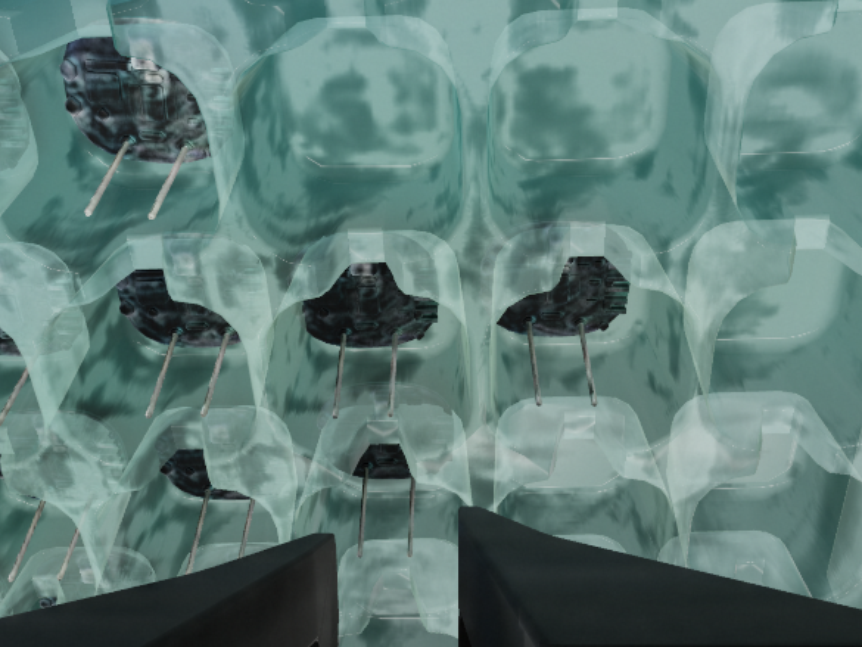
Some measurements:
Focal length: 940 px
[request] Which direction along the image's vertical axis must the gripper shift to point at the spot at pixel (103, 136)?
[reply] Shift up, then it points at the spot at pixel (103, 136).
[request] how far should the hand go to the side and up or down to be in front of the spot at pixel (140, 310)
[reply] Jog 4.4 centimetres left and 2.1 centimetres up.
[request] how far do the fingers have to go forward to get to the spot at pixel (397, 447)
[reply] Approximately 5.3 centimetres.
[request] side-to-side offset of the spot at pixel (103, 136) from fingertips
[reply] It's 4.4 centimetres left.
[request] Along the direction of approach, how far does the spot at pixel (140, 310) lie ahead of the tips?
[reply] Something like 4.6 centimetres.
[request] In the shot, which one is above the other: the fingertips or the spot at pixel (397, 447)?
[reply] In the shot, the spot at pixel (397, 447) is above the fingertips.
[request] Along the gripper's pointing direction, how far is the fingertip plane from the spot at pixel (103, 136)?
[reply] 3.9 centimetres or so.
